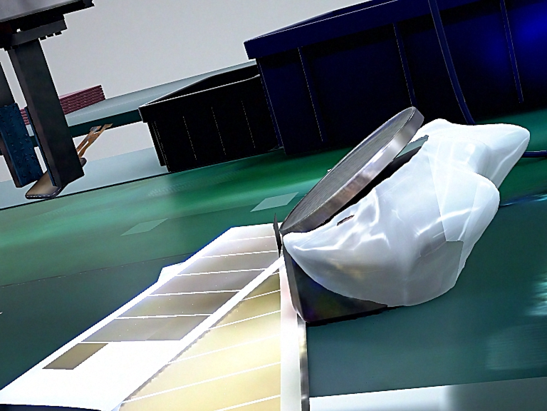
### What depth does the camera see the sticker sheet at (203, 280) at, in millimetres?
556 mm

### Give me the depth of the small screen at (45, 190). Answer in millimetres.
498 mm

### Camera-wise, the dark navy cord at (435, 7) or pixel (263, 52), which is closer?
The dark navy cord at (435, 7)

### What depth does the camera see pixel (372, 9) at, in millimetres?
862 mm

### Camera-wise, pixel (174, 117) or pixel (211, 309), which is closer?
Pixel (211, 309)

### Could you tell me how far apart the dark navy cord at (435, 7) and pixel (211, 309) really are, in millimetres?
306 mm

